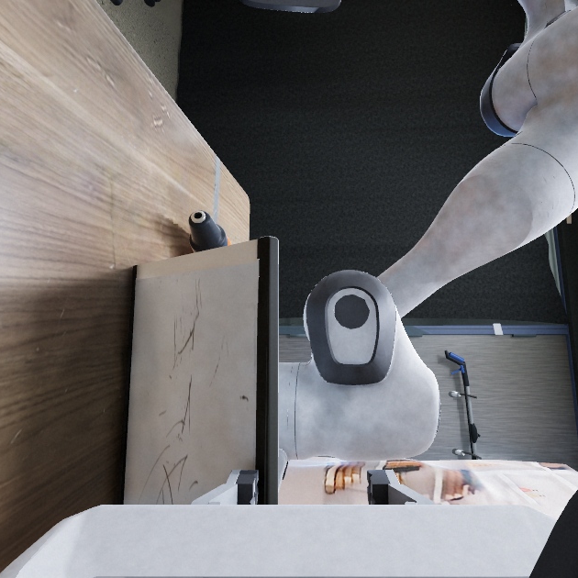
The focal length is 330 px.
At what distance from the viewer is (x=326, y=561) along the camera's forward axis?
11.6 centimetres

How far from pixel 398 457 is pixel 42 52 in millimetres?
429

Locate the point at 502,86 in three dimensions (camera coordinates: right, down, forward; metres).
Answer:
(0.274, -0.260, 0.379)

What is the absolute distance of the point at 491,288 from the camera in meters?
1.760

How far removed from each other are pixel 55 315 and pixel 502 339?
2.071 m

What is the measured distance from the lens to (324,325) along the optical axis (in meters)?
0.297

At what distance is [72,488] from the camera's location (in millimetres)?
286

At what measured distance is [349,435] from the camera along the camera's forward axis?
28.7cm

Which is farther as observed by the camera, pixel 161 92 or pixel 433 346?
pixel 433 346

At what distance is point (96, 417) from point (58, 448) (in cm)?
4.0

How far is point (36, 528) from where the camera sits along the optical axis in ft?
0.841

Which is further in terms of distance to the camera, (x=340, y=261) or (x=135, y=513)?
(x=340, y=261)

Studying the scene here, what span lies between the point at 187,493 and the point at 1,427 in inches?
4.98

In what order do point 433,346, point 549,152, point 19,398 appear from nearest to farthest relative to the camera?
point 19,398
point 549,152
point 433,346

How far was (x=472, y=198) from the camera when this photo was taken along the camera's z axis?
0.335 metres

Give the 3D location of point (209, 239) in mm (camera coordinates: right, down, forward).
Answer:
(-99, -65, 423)

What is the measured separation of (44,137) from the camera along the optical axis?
246 millimetres

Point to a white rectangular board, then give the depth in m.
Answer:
[224, 351], 0.228 m
